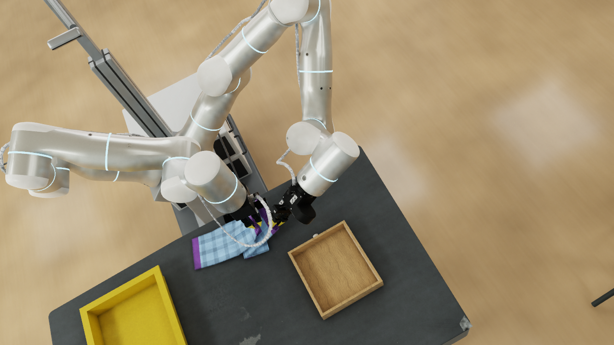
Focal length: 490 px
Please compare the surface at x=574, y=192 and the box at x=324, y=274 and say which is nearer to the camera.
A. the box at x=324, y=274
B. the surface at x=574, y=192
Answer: A
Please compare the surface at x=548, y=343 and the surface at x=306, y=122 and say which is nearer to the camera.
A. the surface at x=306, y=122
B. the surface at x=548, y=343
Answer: A
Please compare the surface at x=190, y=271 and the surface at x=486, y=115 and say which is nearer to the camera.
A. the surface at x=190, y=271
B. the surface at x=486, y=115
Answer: A
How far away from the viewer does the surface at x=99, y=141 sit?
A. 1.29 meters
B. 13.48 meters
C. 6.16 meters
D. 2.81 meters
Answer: A
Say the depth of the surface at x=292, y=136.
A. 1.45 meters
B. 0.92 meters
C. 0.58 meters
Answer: A
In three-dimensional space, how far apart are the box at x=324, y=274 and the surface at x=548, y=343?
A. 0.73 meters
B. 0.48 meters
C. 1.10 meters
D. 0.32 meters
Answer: C
